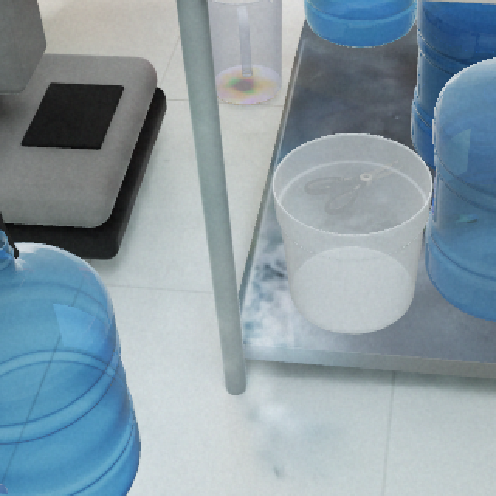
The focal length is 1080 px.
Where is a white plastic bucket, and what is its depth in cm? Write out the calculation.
Location: (358, 210)
Edge pixels: (352, 133), (352, 334)
Span in the image = 334 - 133 = 201 px
Actual span: about 33.2 cm
Distance from the camera = focal length * actual span / span in the image = 1080 * 33.2 / 201 = 178.4 cm
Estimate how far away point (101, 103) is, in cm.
207.5
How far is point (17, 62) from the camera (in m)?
1.895
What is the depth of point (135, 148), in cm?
212.3
